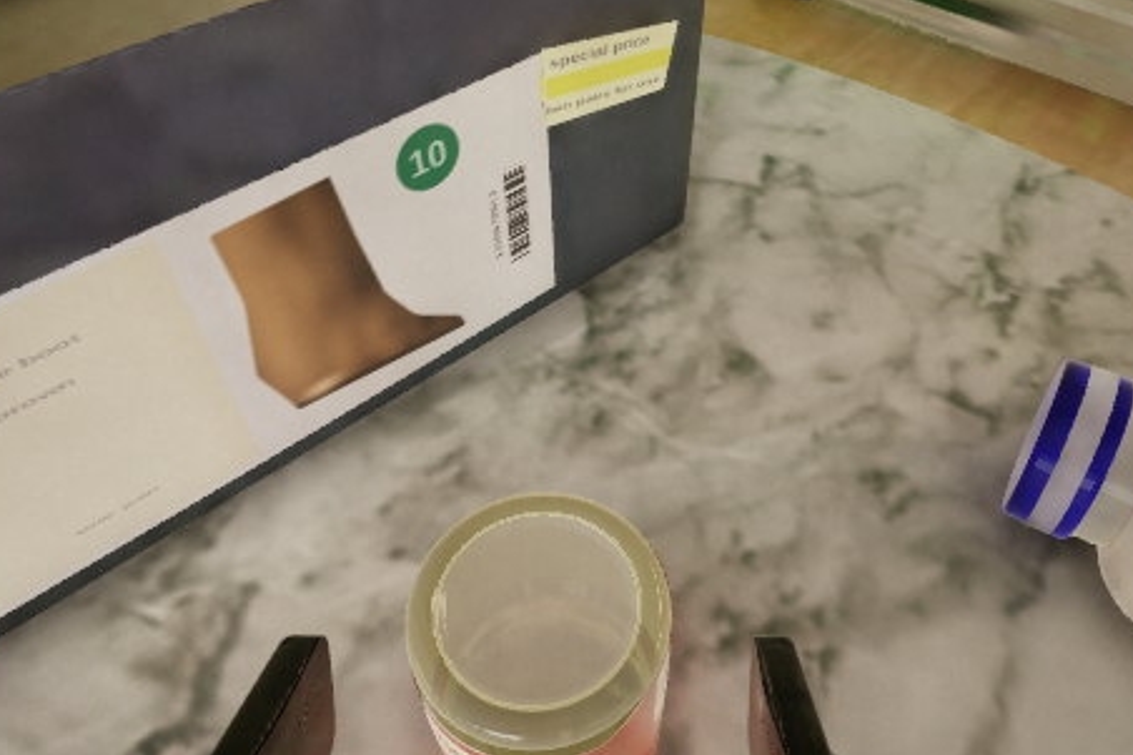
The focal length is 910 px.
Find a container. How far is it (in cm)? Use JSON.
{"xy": [512, 638], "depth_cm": 14.9}
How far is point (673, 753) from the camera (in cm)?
18.2
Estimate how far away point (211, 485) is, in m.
0.213
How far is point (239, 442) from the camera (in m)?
0.211
